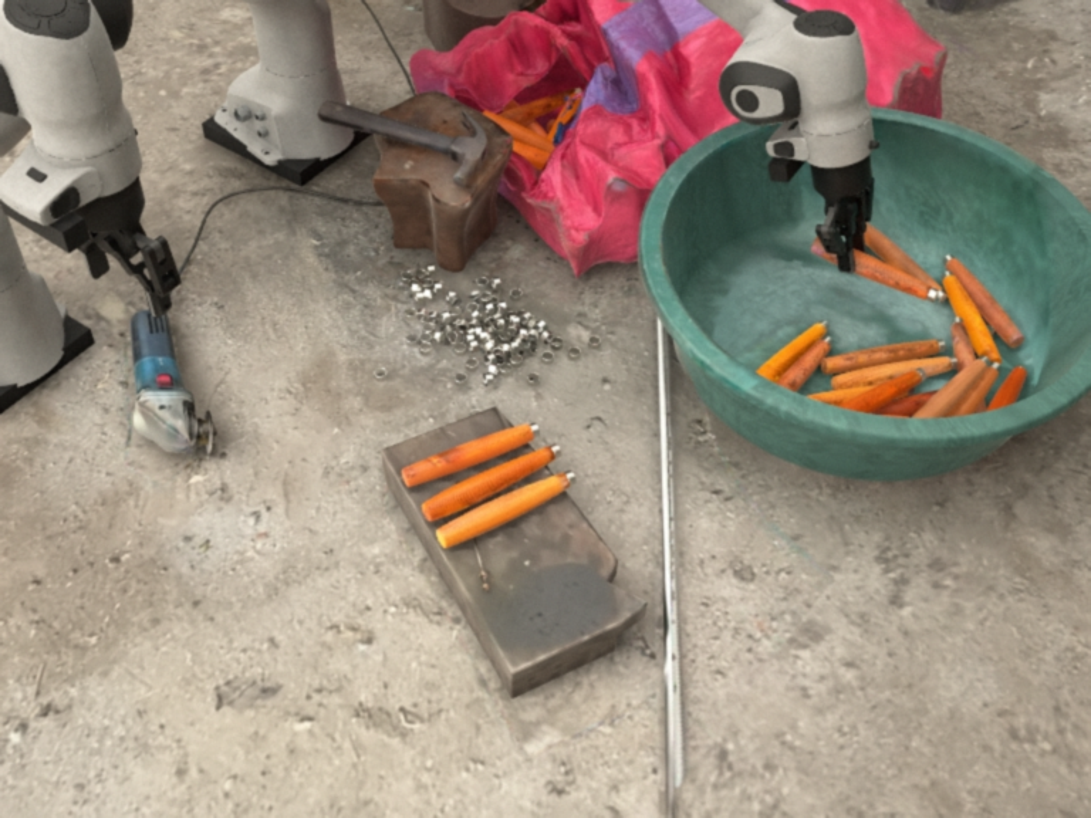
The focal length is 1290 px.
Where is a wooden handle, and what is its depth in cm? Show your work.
Location: (875, 269)
Opposite edges: (855, 260), (934, 300)
Size in pixels = √((934 − 855)² + (300 − 260)²) = 89 px
Physical size ≈ 11.5 cm
Depth = focal length × physical size / size in pixels = 1290 × 11.5 / 89 = 166.7 cm
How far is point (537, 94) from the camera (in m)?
2.117
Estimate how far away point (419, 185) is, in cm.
174.5
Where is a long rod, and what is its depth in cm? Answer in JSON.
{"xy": [669, 797], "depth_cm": 131.2}
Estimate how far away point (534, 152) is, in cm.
192.6
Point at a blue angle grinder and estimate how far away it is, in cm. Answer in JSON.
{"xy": [169, 428], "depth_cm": 155.3}
